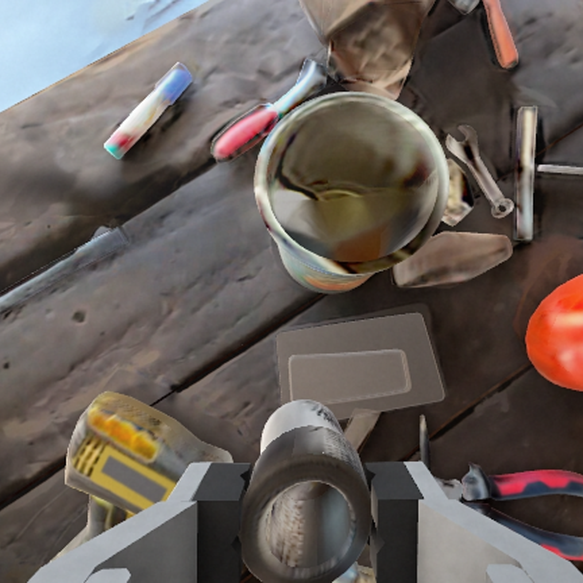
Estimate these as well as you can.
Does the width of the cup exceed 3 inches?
yes
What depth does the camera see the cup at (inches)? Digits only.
12.5
